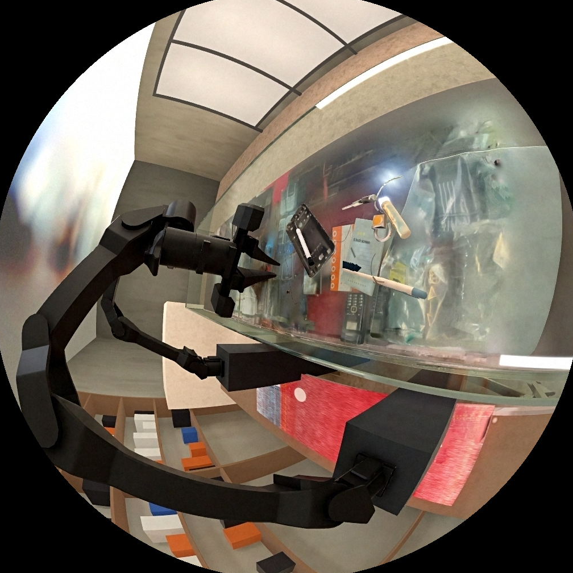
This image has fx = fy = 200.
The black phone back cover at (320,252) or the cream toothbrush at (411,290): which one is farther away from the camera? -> The black phone back cover
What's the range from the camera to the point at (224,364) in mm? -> 643 mm
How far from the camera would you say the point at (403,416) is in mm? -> 242 mm
